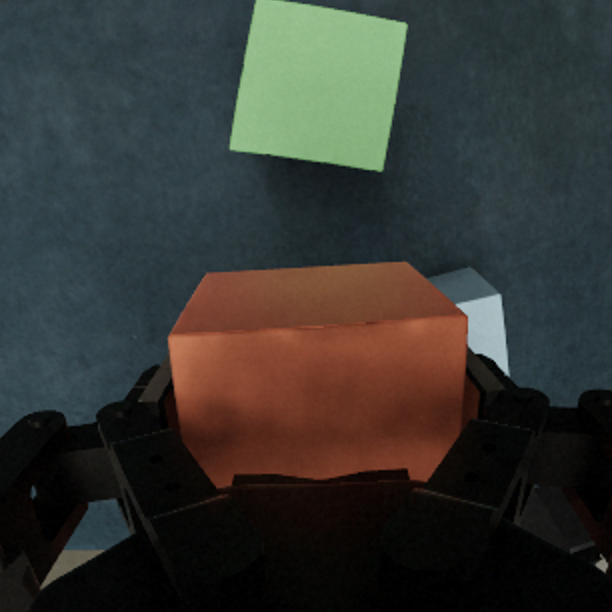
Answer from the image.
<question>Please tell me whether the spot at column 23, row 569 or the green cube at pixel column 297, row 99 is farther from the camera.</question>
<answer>the green cube at pixel column 297, row 99</answer>
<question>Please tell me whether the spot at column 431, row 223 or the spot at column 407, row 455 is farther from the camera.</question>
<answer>the spot at column 431, row 223</answer>
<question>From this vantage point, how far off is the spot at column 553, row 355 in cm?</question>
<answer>41.2 cm</answer>
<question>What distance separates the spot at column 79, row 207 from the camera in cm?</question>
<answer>36.3 cm</answer>
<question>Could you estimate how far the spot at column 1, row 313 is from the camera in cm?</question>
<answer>38.8 cm</answer>
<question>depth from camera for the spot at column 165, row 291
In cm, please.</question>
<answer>38.5 cm</answer>
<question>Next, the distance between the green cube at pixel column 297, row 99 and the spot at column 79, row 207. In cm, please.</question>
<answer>22.3 cm</answer>
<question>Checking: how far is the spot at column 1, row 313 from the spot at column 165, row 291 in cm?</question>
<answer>15.0 cm</answer>
